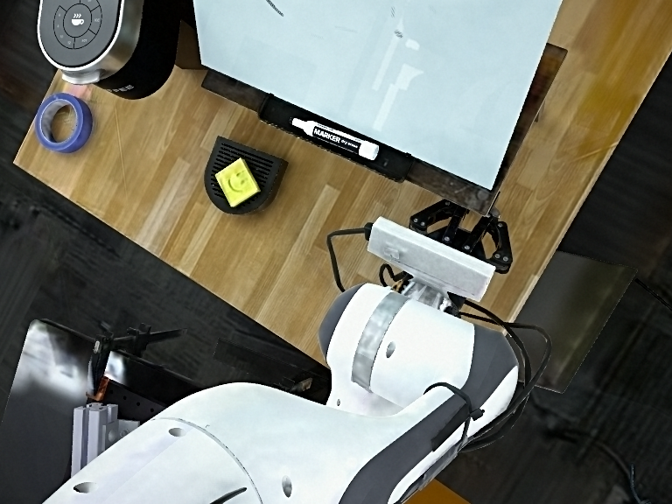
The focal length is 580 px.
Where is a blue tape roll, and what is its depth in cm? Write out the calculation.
Pixel: (40, 125)
Opposite edges: (54, 151), (73, 95)
Apparent span = √((73 − 54)² + (151 − 95)²) = 59 px
Physical span ≈ 10.3 cm
Depth = focal length × physical span ÷ apparent span = 580 × 10.3 ÷ 59 = 101.3 cm
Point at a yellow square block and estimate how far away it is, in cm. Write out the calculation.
Pixel: (231, 177)
Opposite edges: (228, 165), (246, 199)
Apparent span = √((246 − 228)² + (199 − 165)²) = 38 px
Physical span ≈ 6.1 cm
Depth = focal length × physical span ÷ apparent span = 580 × 6.1 ÷ 38 = 93.1 cm
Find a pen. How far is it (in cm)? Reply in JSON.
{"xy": [328, 134], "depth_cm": 67.6}
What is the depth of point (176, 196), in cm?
97.8
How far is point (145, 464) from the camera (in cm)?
29.1
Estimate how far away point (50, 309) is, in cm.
193.7
